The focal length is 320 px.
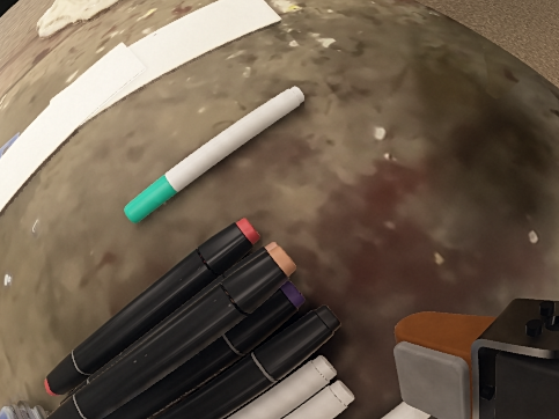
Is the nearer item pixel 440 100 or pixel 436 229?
pixel 436 229

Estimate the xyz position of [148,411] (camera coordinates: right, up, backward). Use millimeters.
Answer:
(-59, -91, -117)

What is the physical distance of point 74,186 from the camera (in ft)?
0.684

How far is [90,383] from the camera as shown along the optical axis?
0.112 metres

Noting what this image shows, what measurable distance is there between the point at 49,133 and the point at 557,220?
1.281 ft

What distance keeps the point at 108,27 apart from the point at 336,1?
0.295 meters

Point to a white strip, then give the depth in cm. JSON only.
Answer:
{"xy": [104, 88], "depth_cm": 25.0}

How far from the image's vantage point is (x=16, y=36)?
0.522m

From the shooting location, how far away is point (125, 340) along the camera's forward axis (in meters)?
0.136

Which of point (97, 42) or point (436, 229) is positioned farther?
point (97, 42)

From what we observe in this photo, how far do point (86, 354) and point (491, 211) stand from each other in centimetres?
21.6

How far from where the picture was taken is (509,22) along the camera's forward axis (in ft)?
3.634

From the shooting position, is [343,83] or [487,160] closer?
[487,160]

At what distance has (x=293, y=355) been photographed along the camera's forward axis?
0.116 meters

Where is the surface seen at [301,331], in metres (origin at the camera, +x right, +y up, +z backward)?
(0.008, -0.048, -0.120)

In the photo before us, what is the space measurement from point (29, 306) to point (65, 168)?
0.112 metres

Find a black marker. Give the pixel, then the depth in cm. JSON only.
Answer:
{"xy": [213, 320], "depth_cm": 11.4}

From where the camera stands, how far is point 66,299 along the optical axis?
16.9 cm

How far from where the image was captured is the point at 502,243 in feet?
0.418
